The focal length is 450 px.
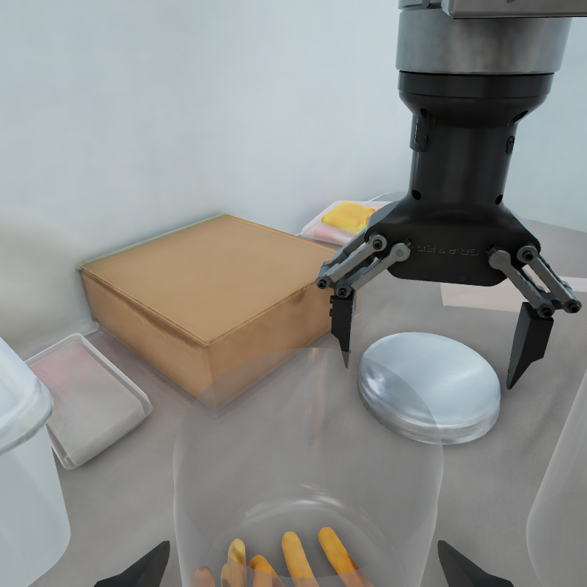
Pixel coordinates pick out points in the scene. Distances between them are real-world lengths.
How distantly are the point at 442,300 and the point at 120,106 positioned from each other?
1.032 feet

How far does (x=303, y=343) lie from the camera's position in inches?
13.47

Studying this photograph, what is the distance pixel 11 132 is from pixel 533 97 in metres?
0.308

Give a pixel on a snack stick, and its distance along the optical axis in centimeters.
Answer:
(300, 567), 20.0 centimeters

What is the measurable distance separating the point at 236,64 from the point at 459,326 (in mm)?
309

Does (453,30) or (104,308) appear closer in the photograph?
(453,30)

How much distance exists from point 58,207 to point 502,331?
35.8 cm

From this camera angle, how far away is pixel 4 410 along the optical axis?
6.72 inches

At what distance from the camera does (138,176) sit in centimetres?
37.1

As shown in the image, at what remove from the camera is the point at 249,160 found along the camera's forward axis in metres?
0.458

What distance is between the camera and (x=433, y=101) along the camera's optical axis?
0.633 ft

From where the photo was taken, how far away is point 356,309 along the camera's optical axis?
39.3 cm

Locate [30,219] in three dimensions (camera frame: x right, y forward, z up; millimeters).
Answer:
(-187, 320, 53)

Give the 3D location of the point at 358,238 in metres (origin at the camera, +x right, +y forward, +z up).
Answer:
(0.041, 0.277, 0.035)

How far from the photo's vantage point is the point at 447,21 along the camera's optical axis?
0.173 m

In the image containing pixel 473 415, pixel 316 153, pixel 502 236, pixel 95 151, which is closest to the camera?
pixel 502 236

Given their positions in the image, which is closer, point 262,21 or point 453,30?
point 453,30

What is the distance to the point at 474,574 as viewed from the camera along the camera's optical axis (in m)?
0.144
